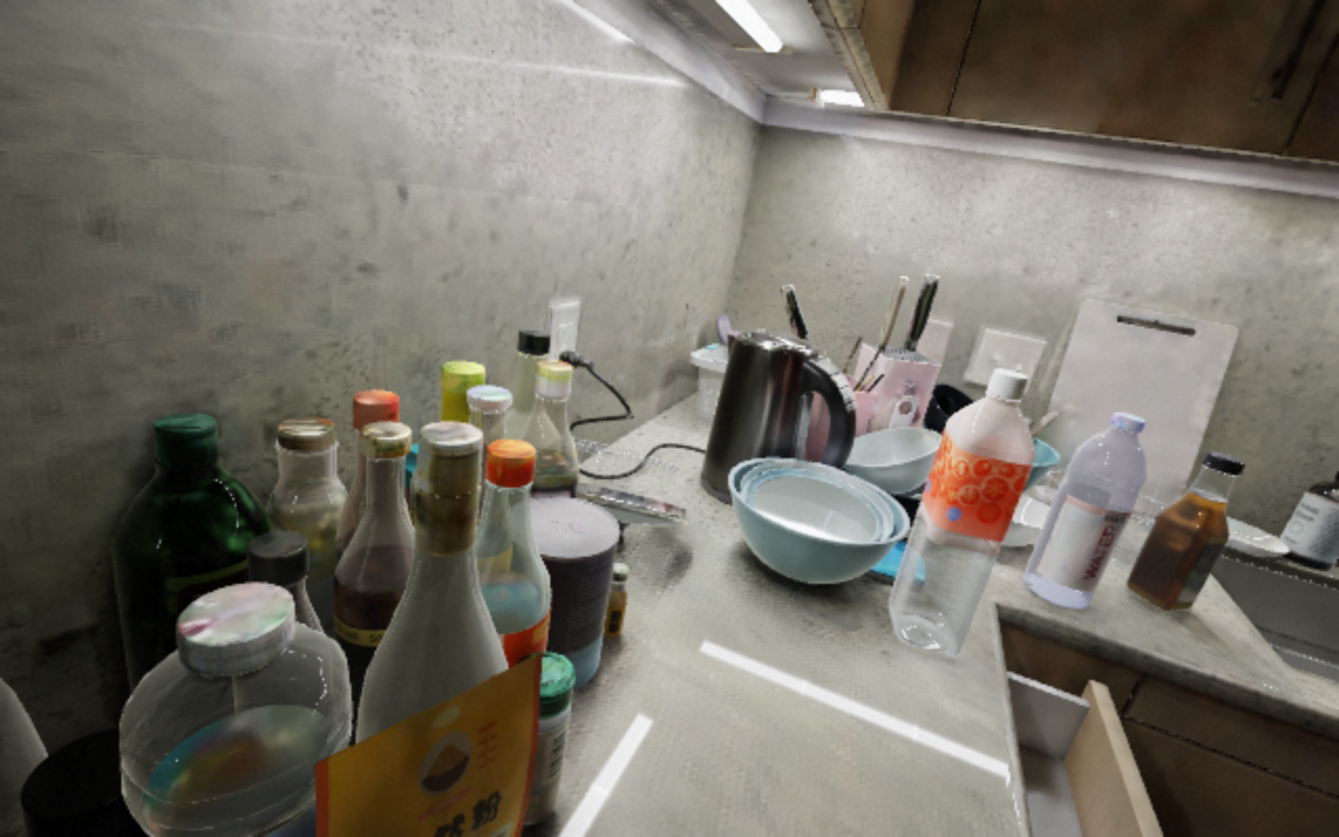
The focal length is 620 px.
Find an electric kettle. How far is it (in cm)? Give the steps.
Position in the image: (743, 417)
Endpoints: (715, 408), (855, 436)
Span in pixels = √((855 − 715)² + (436 − 408)²) = 143 px
Actual span ≈ 20.1 cm
Distance = focal length × actual span ÷ span in pixels = 620 × 20.1 ÷ 143 = 87.1 cm
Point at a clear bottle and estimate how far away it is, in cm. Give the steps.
Position in the image: (952, 501)
Endpoints: (921, 648), (1013, 372)
Span in pixels = √((1013 − 921)² + (648 − 372)²) = 291 px
Actual span ≈ 30.2 cm
Distance = focal length × actual span ÷ span in pixels = 620 × 30.2 ÷ 291 = 64.3 cm
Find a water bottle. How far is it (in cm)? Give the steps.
Position in the image: (1099, 465)
Endpoints: (1049, 600), (1133, 415)
Span in pixels = √((1133 − 1049)² + (600 − 415)²) = 203 px
Actual span ≈ 25.4 cm
Distance = focal length × actual span ÷ span in pixels = 620 × 25.4 ÷ 203 = 77.6 cm
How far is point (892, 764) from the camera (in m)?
0.52
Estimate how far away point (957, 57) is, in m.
0.92
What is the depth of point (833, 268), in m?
1.36
